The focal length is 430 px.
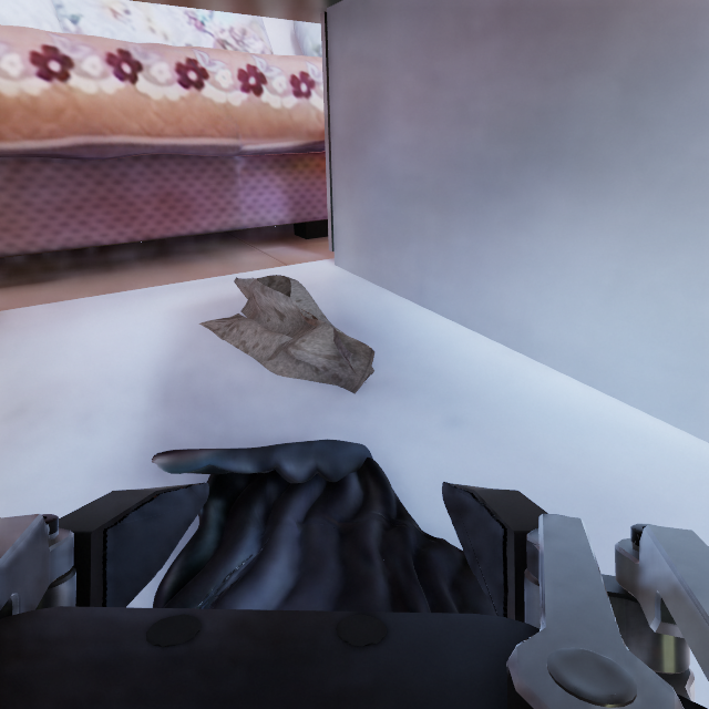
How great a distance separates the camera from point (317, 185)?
1.080 meters

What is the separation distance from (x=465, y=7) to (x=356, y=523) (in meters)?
0.381

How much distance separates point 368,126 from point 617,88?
27.6 cm

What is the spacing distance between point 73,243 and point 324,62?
63.3 centimetres

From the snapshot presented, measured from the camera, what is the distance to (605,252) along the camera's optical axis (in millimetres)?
286

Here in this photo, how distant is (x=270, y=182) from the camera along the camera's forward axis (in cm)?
101.4

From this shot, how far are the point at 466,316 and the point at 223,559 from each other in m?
0.315

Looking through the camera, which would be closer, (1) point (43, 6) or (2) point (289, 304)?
(2) point (289, 304)

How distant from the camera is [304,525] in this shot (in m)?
0.187

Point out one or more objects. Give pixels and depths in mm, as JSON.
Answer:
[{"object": "grey brown cloth", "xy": [296, 349], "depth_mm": 319}]

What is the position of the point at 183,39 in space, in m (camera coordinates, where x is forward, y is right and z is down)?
(1.144, -0.456, -0.840)

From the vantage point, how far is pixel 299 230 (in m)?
1.227

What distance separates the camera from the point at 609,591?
67mm

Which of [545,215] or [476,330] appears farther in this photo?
[476,330]

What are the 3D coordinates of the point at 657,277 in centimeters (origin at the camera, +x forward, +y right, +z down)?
(26.2, 18.5, -4.7)

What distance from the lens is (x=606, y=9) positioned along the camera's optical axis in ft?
0.825

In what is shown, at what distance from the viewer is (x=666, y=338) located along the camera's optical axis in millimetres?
266

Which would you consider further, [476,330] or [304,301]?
[476,330]
